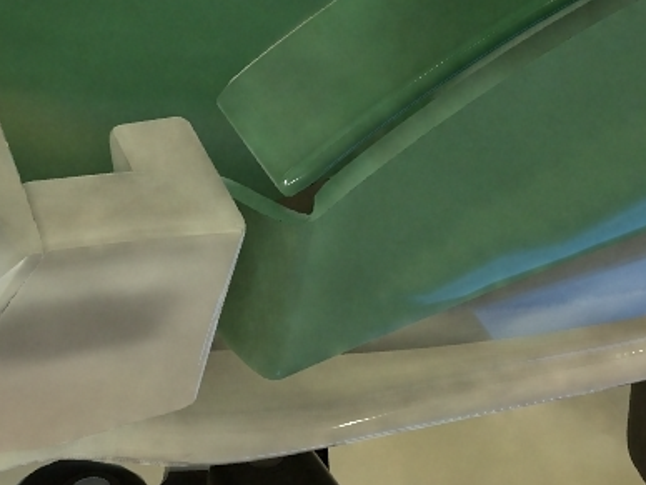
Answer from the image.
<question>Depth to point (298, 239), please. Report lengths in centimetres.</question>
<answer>6.4 centimetres</answer>
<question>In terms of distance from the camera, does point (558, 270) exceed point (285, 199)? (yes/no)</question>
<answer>yes</answer>
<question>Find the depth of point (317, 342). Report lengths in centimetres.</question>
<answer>7.0 centimetres</answer>
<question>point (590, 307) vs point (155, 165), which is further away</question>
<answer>point (590, 307)</answer>
